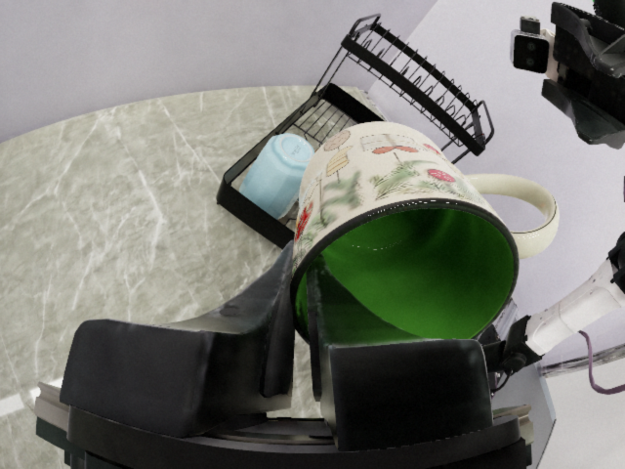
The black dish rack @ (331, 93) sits 617 millimeters from the camera.
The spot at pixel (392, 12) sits 543 millimeters from the camera.
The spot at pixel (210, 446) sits 23 millimeters from the camera.
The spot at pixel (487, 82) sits 560 millimeters from the camera.
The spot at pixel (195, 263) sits 370 millimeters from the camera.
